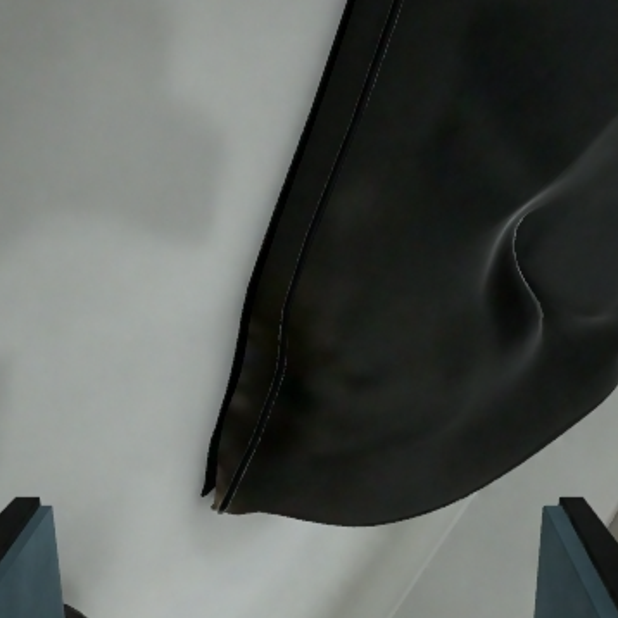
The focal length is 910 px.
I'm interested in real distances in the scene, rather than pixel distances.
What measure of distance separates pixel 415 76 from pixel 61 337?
0.387 ft

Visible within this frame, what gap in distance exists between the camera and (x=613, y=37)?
269 mm

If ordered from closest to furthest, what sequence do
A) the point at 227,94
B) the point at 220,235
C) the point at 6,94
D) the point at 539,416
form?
the point at 6,94 < the point at 227,94 < the point at 220,235 < the point at 539,416

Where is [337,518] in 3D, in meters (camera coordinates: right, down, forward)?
(0.010, 0.074, 0.315)

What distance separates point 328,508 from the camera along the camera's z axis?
31.2 cm

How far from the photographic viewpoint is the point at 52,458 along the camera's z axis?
0.24 meters

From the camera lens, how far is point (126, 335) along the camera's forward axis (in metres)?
0.24

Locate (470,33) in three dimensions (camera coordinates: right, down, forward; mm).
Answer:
(44, -74, 253)

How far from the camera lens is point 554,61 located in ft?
0.86

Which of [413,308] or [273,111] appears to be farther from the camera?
[413,308]

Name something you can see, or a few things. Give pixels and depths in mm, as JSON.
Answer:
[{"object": "black bag", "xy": [397, 385], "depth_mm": 291}]

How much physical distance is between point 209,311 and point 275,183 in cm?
4.1

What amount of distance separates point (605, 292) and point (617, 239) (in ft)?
0.06

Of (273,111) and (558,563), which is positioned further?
(273,111)

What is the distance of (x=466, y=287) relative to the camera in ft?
0.95

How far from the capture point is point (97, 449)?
25.0cm

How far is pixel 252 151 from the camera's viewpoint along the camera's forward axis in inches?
9.87

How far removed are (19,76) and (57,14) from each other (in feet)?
0.04
